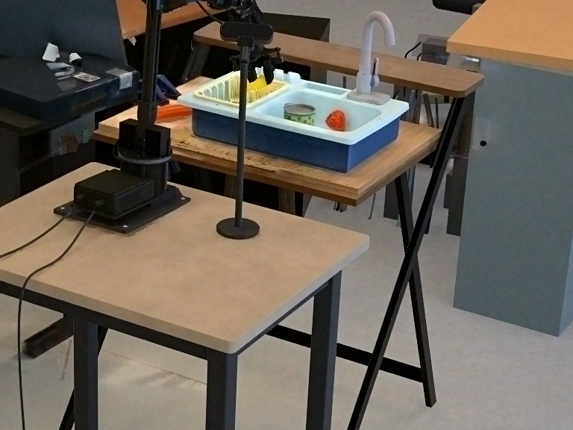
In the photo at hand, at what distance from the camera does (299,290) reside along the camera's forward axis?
2.340m

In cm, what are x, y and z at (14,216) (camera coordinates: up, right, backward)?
(-0.2, -47.6, -255.4)

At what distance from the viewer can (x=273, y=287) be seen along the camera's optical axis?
234.7cm

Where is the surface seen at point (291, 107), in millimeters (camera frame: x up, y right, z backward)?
(210, 10, -2860)

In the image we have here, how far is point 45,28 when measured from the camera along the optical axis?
3515mm

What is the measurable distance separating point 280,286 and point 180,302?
0.562ft

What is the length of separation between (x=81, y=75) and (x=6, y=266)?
1.080 meters

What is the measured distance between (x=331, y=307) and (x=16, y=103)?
1.067 m

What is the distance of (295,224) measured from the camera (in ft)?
8.463

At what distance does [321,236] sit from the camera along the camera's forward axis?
2.538 meters

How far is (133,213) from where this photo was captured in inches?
100.88

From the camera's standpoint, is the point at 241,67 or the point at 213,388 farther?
the point at 241,67

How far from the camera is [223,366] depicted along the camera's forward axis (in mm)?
2224

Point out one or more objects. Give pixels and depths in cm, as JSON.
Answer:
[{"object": "red strawberry", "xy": [337, 125], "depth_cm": 286.6}, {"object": "faucet spout", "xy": [366, 80], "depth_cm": 289.2}, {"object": "yellow dish rack", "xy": [236, 75], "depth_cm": 298.3}]

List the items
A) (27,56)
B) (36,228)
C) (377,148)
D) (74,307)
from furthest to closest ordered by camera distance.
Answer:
(27,56) > (377,148) > (36,228) > (74,307)

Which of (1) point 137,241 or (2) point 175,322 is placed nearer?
(2) point 175,322

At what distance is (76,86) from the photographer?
3294 millimetres

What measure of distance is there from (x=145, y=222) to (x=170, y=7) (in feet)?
1.232
